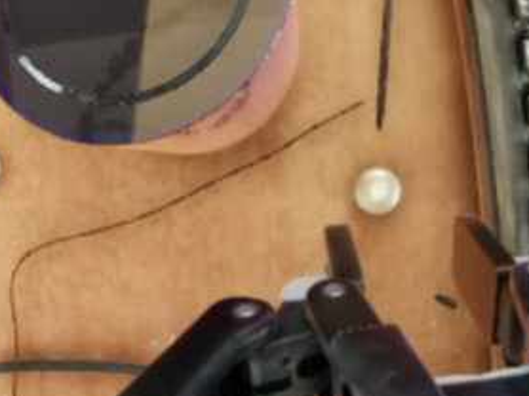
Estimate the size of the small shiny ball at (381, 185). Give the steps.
Physical span ≈ 1.7 cm
Endpoints: (360, 207), (393, 174)
Span in the image = sqrt((393 - 360)^2 + (207 - 174)^2) = 47 px
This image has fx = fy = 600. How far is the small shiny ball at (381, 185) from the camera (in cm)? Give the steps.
Depth = focal length * physical span / span in the image = 600 * 1.7 / 47 = 21.7 cm
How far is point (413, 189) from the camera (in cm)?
22.3
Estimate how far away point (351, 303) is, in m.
0.117
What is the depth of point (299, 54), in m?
0.223
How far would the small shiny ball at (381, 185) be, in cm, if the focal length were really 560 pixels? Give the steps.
Depth = focal length * physical span / span in the image = 560 * 1.7 / 47 = 20.3 cm
